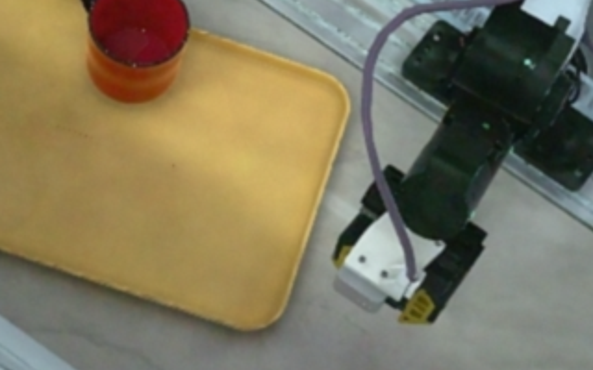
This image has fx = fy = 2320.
**Depth reading at the spot at column 536, row 228?**
2.11 meters

**Could you check if the red cup at column 132, row 30 is closer to the camera than 1 meter?**
No

**From where this photo was taken, how far away is the spot at column 73, row 219?**
2.04 meters

**Is the gap between the camera and the spot at column 358, row 45 smaller than 1 meter?**
No

**So how far away from us is the spot at column 2, row 228 in this picture?**
2.02 meters

**Estimate depth: the spot at column 297, row 100.**
2.12 meters

**Depth reading at the spot at column 345, row 356?**
2.03 meters

